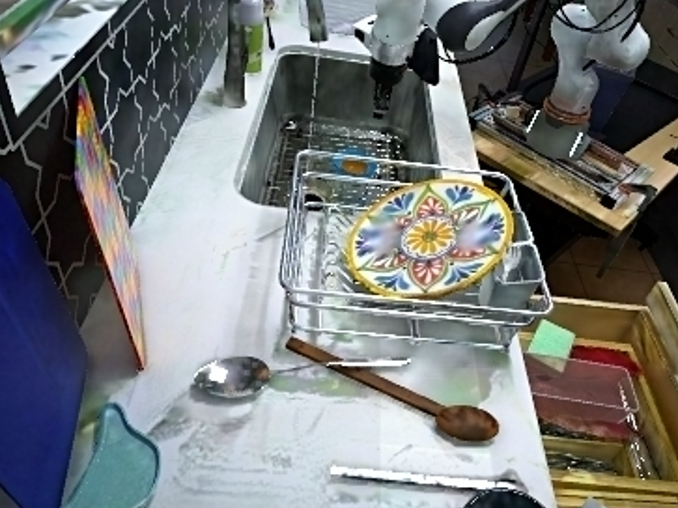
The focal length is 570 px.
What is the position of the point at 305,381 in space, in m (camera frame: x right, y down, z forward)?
(-0.046, 0.175, 0.783)

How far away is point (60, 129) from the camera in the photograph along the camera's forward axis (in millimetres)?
674

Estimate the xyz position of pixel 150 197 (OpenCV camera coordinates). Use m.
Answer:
(-0.337, -0.102, 1.029)

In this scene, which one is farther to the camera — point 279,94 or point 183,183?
point 279,94

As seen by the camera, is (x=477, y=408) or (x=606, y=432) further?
(x=606, y=432)

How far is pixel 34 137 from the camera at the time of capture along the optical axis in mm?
618

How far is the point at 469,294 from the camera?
90.8cm

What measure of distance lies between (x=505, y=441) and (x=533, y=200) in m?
1.03

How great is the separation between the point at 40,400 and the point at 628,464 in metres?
0.87

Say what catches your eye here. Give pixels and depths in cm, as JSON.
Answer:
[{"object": "blue cutting board", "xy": [14, 404], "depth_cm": 54.4}, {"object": "painted plate", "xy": [456, 241], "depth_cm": 88.0}, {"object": "metal dish rack", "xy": [292, 290], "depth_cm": 73.0}, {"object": "cutlery trays", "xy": [673, 488], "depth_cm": 88.1}, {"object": "multicolour board", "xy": [90, 174], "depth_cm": 62.5}, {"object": "brown wooden spoon", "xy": [454, 423], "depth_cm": 74.4}]

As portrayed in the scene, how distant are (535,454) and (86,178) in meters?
0.64

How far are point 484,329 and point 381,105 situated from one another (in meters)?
0.53

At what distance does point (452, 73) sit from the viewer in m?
1.56

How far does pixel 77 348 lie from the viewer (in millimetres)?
726

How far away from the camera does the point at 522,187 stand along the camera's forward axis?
5.363ft

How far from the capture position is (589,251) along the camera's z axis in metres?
2.52

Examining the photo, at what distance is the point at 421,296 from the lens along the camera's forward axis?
0.81 m

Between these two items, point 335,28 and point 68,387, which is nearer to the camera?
point 68,387
